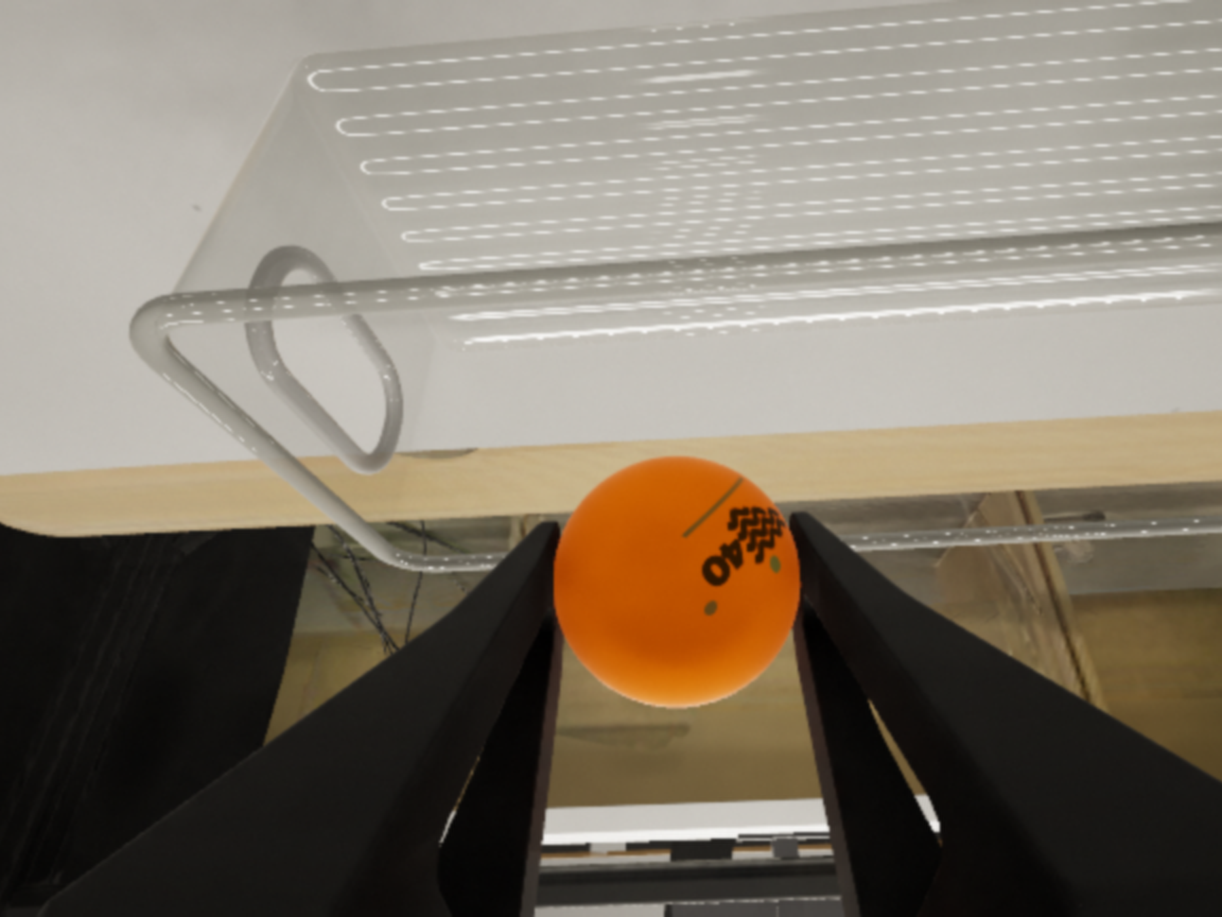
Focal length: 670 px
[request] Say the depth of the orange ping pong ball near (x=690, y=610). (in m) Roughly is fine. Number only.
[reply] 0.09
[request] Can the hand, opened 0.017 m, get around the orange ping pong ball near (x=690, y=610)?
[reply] Nope
